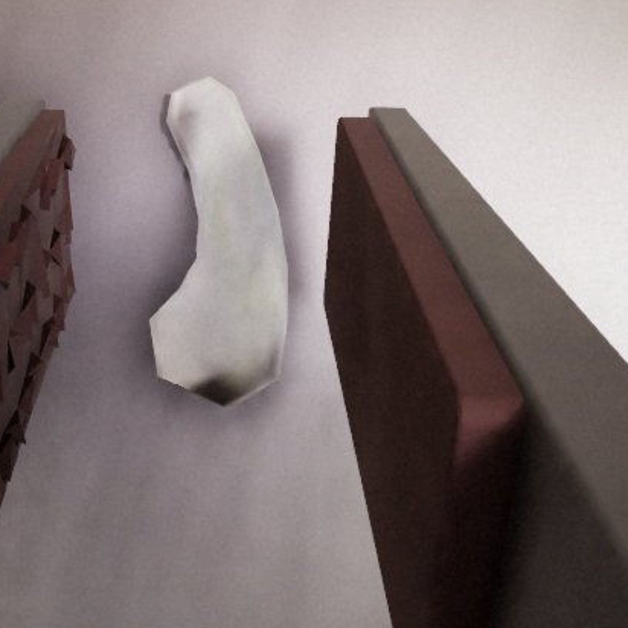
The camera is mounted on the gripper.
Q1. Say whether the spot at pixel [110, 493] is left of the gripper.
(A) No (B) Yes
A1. (B)

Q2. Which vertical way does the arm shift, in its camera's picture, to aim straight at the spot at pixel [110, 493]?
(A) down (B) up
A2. (A)

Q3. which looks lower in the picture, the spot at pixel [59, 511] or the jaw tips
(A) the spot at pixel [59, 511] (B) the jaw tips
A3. (A)

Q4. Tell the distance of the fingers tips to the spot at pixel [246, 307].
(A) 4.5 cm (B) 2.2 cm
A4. (B)

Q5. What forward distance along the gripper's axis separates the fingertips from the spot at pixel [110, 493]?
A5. 1.0 cm

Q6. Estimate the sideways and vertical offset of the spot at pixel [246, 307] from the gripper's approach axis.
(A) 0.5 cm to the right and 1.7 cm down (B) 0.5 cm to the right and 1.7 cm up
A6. (A)

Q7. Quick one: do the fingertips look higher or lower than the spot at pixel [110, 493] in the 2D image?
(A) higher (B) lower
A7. (A)

